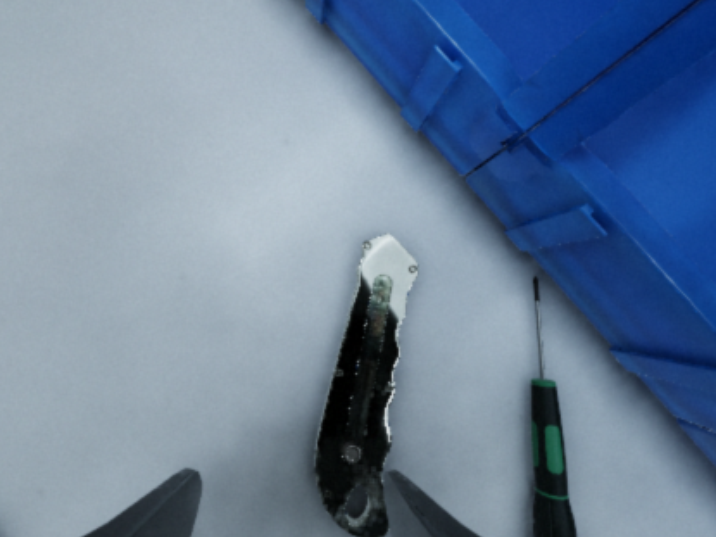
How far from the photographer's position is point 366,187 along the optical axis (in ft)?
0.57

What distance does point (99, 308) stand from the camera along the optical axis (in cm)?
14.7

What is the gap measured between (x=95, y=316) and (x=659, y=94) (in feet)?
1.02

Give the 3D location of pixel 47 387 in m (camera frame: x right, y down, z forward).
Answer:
(-0.158, 0.060, 0.141)

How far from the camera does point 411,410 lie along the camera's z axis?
17.0 cm

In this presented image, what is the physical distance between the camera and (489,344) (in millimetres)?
179

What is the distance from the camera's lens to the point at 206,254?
6.22 inches

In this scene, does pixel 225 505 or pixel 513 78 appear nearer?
pixel 513 78

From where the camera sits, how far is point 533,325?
18.3 cm

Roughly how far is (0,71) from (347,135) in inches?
7.47

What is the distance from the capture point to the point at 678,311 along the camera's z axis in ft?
0.45

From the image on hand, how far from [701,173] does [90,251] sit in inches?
12.34

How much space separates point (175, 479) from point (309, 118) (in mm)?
167

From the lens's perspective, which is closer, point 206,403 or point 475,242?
point 206,403

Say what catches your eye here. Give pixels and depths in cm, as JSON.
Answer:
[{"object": "utility knife", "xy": [364, 449], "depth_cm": 15.7}]

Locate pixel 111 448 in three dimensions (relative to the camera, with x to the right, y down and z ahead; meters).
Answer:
(-0.124, 0.090, 0.144)

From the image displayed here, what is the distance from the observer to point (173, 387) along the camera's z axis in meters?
0.15

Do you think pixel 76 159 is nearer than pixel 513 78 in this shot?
No
